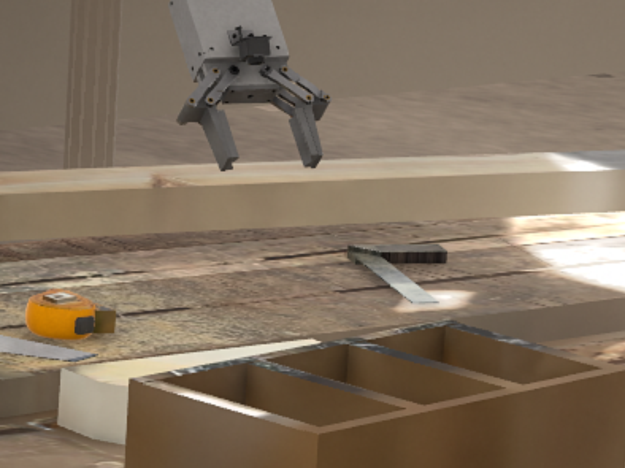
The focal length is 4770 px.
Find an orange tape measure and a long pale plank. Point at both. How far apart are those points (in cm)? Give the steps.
Orange tape measure: pixel (80, 318), depth ≈ 440.8 cm
Long pale plank: pixel (102, 199), depth ≈ 466.4 cm
Difference in the image plane ≈ 11.8 cm
Depth difference = 466.4 - 440.8 = 25.6 cm
Straight-line distance = √(difference in the image plane² + depth difference²) = √(11.8² + 25.6²) = 28.2 cm
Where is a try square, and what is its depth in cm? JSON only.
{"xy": [381, 253], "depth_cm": 483.3}
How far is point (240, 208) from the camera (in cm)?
477.0
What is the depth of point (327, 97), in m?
4.619
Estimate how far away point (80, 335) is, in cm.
441.6
